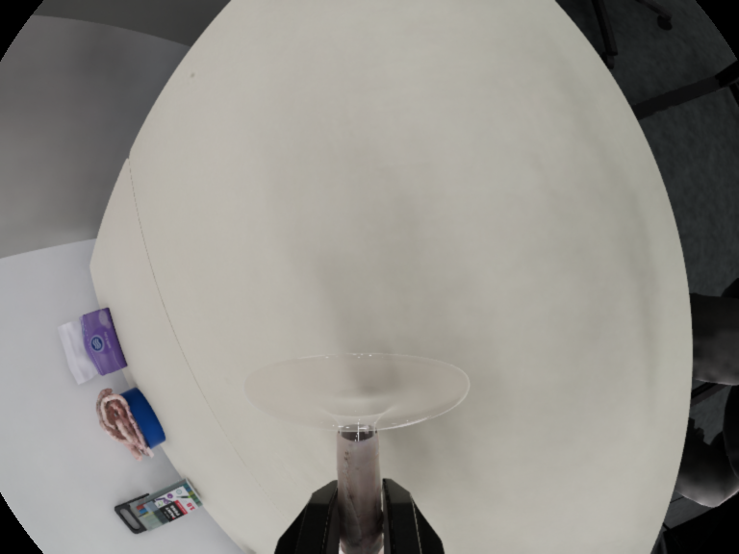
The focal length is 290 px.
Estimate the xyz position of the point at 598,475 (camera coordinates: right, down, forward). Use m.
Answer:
(0.141, 0.122, 0.113)

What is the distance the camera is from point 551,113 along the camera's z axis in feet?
0.320

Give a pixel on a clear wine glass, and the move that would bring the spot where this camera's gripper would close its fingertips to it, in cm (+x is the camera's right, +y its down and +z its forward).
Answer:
(396, 391), offset (1.1, -5.2, -2.0)

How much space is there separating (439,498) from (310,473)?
11.5cm

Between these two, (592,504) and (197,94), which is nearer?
(592,504)

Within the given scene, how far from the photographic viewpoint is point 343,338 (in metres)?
0.167

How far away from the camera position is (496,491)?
0.145 metres

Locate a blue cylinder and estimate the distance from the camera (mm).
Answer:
(139, 409), 369 mm

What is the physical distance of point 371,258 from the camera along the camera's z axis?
14.9cm

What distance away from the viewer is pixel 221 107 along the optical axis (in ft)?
0.573

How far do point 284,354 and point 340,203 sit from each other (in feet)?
0.358

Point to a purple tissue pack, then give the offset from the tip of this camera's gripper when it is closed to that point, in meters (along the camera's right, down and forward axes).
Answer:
(89, 341), offset (-0.498, 0.030, 0.246)

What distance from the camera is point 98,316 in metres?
0.370

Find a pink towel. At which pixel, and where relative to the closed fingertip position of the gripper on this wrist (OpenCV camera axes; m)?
[115, 426], offset (-0.433, 0.171, 0.224)

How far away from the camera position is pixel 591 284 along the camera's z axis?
0.346 feet

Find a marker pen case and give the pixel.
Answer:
(171, 501)

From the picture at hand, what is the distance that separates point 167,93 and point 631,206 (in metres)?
0.368

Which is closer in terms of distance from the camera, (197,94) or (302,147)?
(302,147)

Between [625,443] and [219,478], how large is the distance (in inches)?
18.68

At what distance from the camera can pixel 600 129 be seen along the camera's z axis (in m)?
0.089

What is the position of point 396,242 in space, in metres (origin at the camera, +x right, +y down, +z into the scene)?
(0.013, -0.017, 0.141)
